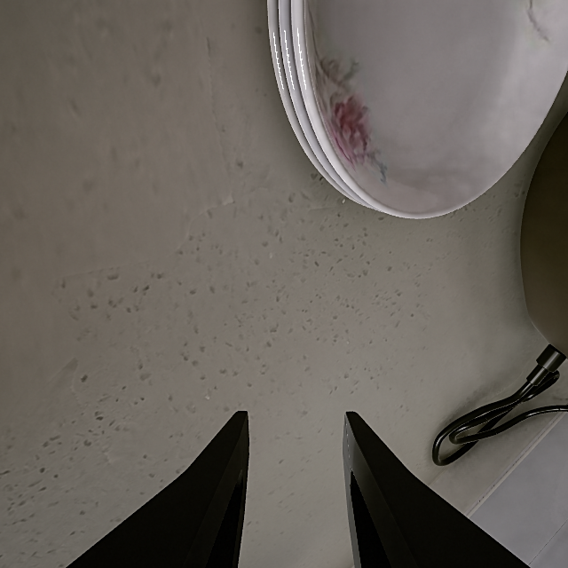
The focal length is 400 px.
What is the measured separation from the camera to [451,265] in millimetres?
273

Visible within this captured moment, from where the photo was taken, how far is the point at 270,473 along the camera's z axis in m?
0.259

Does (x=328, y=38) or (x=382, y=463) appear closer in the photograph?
(x=382, y=463)

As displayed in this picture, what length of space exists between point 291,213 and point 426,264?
11.4cm

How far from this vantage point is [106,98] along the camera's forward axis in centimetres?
13.2

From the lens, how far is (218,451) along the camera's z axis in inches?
3.29

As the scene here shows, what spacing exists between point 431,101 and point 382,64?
0.112 ft

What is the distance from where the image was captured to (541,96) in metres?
0.192

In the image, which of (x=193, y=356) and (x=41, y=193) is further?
(x=193, y=356)

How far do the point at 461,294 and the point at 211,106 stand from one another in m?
0.223

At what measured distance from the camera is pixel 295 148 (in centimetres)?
17.6

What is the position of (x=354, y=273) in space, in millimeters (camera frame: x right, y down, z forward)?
(40, -6, 226)

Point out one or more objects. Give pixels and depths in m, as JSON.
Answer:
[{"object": "black power cord", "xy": [537, 383], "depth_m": 0.361}]

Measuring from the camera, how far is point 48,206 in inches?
5.35

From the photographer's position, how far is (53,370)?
0.159 meters

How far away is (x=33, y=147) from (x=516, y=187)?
0.281 m

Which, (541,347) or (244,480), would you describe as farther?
(541,347)

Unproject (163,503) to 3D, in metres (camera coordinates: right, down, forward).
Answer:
(-0.019, 0.035, 0.065)
